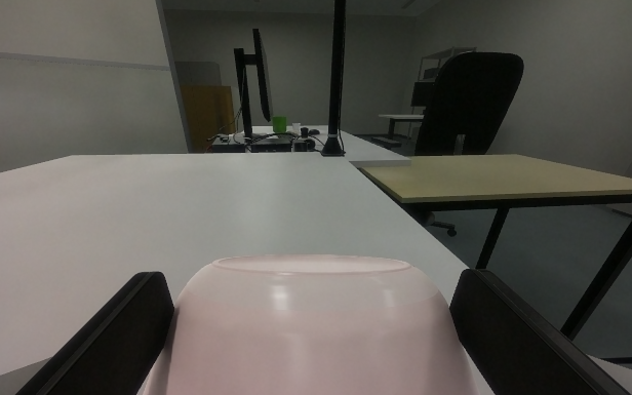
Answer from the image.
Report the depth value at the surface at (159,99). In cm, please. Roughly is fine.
108 cm

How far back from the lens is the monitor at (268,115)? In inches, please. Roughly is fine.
40 in

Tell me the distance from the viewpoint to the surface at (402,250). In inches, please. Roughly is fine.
10 in

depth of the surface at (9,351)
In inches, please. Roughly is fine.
5 in

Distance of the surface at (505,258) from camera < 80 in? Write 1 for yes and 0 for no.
1

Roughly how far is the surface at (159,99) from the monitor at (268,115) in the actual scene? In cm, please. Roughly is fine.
53 cm

